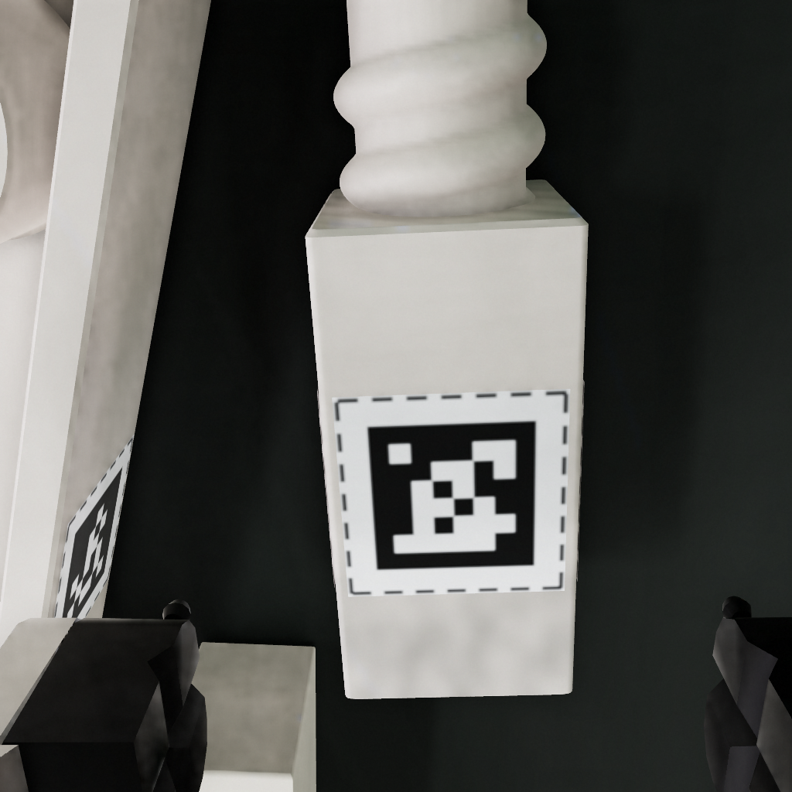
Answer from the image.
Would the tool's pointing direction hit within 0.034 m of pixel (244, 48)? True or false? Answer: false
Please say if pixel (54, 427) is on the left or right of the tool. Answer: left
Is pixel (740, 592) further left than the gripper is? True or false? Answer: false
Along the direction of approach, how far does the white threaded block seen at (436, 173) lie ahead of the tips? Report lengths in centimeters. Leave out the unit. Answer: 2.8
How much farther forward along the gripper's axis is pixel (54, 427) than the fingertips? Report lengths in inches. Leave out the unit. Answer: 1.0
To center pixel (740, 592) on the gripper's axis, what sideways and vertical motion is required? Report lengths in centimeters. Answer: 5.0 right; 2.9 down
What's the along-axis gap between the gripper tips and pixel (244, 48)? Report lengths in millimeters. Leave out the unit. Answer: 56
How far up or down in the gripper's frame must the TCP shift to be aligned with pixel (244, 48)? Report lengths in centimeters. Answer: 5.5 up
